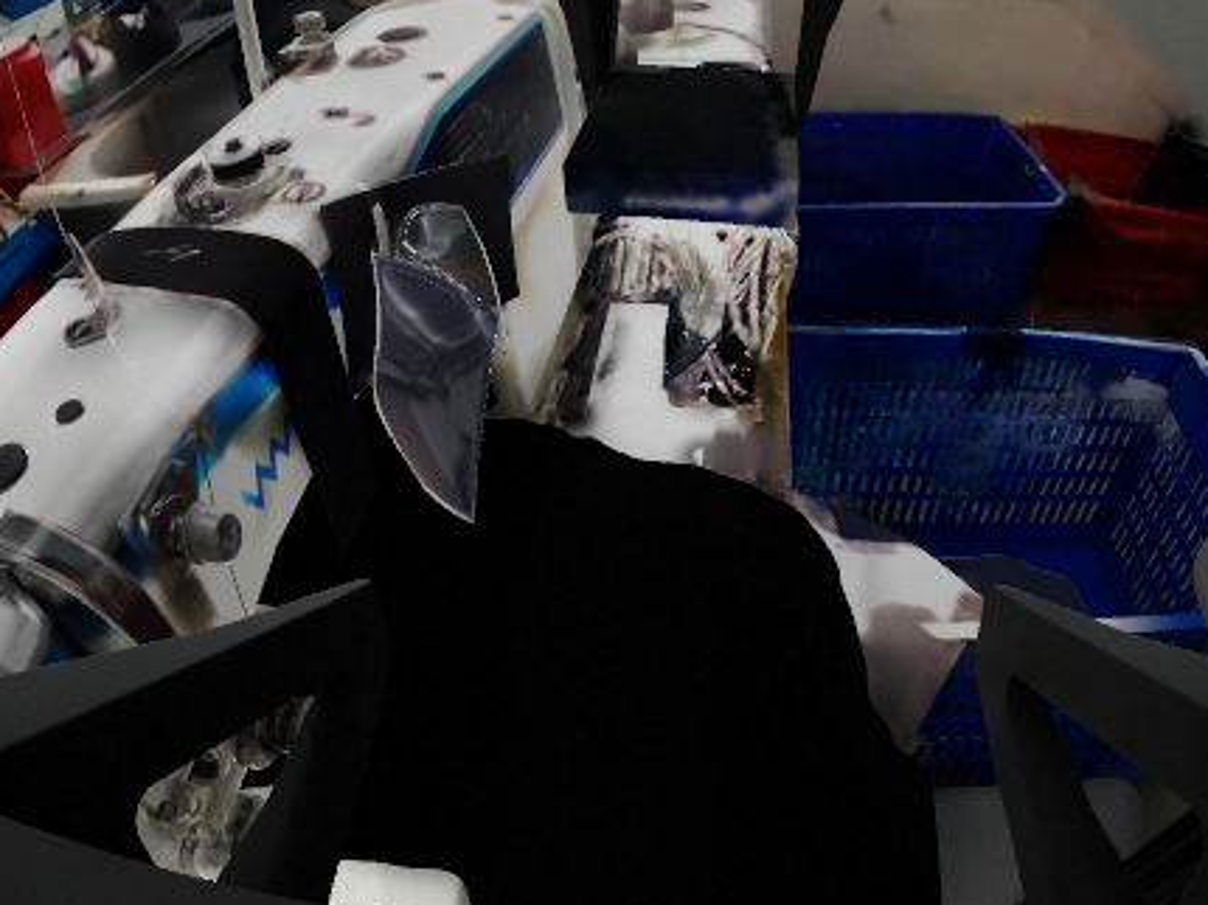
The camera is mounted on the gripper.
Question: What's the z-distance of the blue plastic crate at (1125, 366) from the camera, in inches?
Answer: 42.7

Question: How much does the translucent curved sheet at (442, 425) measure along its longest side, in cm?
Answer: 11.3

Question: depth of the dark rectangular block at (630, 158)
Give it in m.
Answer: 0.207

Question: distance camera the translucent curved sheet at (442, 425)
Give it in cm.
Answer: 27.3

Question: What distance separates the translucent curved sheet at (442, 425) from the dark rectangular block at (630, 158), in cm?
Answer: 11.8

